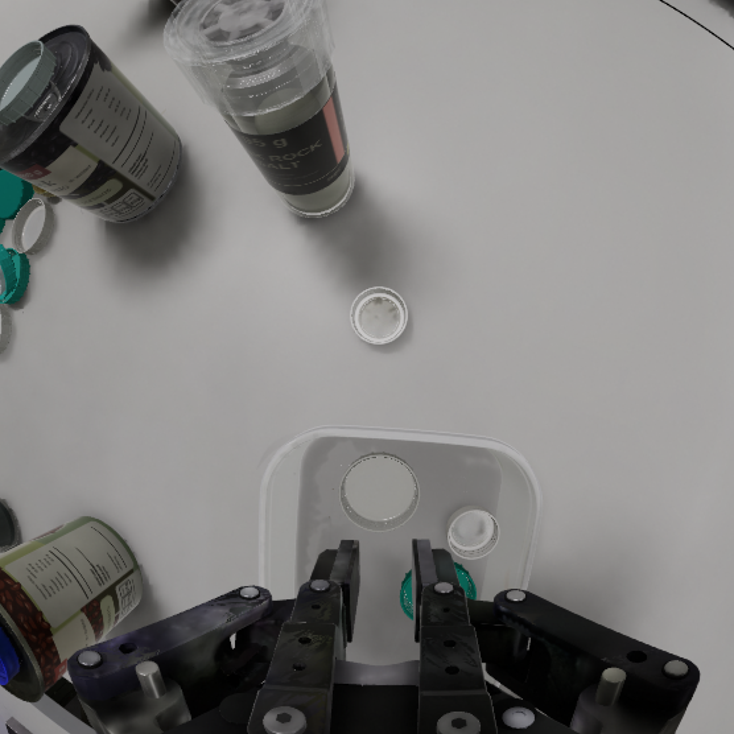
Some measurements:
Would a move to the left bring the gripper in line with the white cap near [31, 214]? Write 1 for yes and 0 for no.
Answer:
1
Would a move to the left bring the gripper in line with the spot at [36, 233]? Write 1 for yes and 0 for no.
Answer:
1
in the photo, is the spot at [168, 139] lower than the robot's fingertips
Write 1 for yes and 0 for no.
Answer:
0.
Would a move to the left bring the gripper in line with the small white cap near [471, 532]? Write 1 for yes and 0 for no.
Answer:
0
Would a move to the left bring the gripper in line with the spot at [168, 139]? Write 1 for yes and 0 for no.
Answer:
1
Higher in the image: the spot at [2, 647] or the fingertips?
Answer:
The fingertips.
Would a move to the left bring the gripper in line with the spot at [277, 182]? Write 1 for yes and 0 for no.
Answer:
1
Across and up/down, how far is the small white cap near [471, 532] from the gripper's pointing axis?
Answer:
Right by 44 millimetres, then down by 13 millimetres.
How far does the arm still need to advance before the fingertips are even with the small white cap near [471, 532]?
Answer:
62 millimetres.
